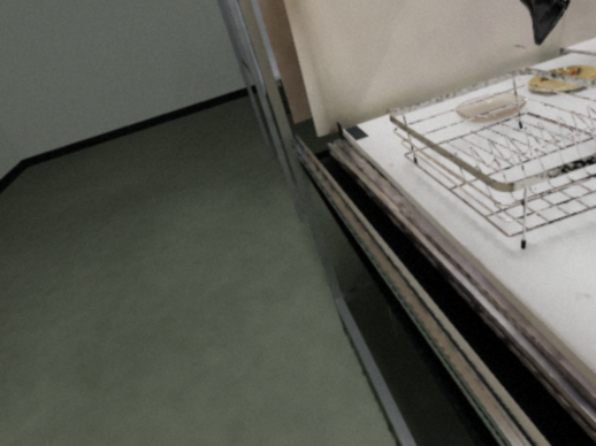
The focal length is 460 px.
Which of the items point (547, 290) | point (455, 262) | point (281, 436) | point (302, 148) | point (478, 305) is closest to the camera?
point (547, 290)

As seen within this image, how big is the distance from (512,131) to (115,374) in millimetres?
1681

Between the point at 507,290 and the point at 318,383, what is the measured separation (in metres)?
1.078

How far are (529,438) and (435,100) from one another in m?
0.660

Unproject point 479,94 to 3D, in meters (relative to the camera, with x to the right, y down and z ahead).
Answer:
(0.476, -0.337, 1.190)

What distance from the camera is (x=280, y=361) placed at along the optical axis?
1.662m

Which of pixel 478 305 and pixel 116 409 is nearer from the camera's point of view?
pixel 478 305

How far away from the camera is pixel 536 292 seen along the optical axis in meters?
0.541

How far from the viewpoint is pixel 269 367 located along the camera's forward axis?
1.653 meters

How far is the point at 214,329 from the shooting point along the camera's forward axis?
1.932 metres

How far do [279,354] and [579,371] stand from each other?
132.6 centimetres

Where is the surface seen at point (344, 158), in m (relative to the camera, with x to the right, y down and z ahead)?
(0.116, -0.161, 1.138)

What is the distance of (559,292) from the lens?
1.740ft

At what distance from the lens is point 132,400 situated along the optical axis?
67.52 inches

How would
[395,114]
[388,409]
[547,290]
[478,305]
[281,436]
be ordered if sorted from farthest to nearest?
[281,436], [388,409], [395,114], [478,305], [547,290]

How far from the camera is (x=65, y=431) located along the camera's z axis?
1683mm

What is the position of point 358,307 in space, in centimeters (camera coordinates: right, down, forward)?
(23.4, 32.5, 178.6)

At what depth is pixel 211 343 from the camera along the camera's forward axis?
1863 mm

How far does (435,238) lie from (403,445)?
59.3 cm

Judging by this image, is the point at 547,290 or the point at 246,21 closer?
the point at 547,290

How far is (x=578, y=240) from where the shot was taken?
0.597 meters

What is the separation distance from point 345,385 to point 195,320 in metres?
0.811

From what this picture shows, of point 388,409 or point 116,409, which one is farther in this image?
point 116,409
